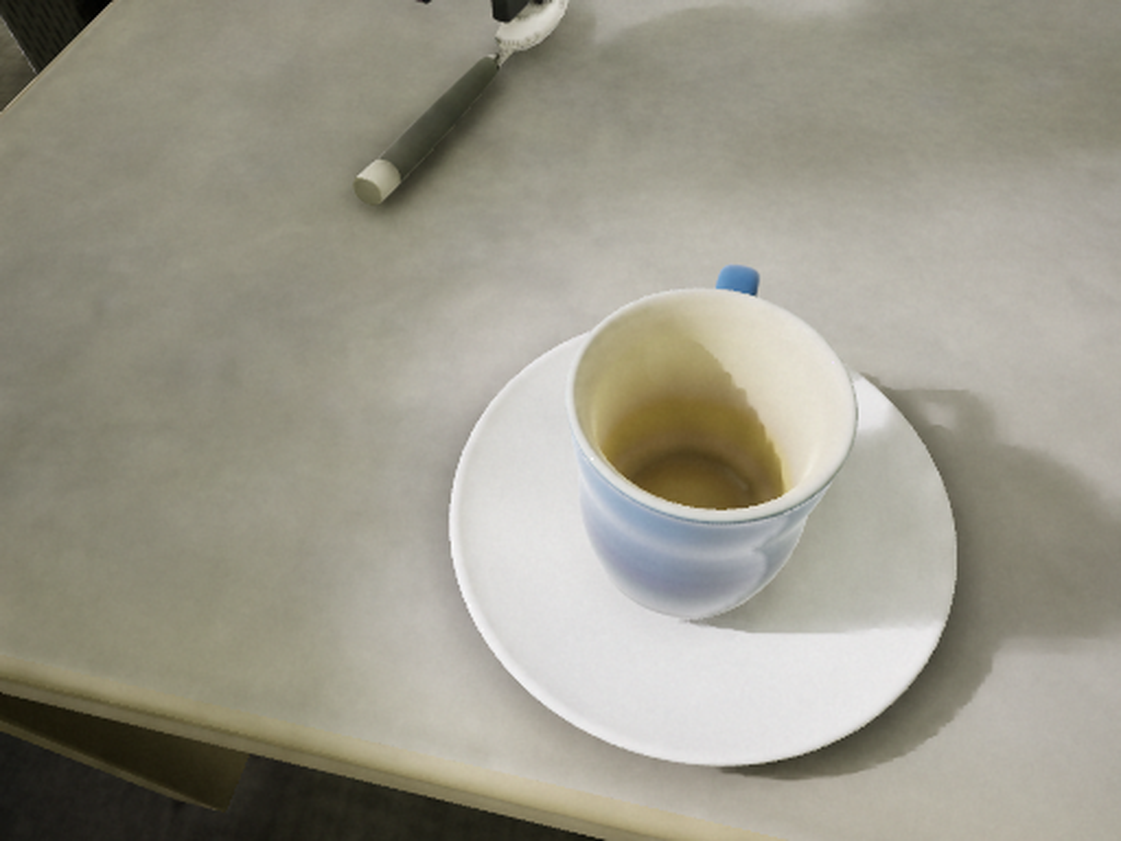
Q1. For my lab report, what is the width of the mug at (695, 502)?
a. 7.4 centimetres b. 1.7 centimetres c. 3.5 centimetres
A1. a.

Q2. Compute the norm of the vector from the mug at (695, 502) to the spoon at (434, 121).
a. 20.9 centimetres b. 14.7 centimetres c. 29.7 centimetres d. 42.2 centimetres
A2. a.

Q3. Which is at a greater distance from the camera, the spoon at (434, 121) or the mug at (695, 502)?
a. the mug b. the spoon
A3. b.

